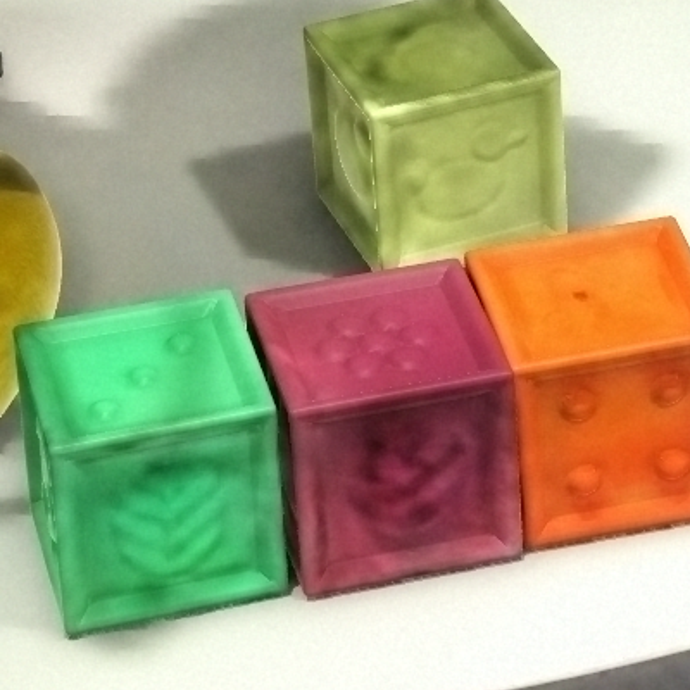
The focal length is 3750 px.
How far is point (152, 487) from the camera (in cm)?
86.5
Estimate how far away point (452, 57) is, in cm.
99.6
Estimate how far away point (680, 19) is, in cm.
111.7
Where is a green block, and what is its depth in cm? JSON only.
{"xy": [185, 532], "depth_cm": 87.4}
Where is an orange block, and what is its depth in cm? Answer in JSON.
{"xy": [651, 366], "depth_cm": 88.2}
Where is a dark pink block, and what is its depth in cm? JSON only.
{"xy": [406, 380], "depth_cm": 87.2}
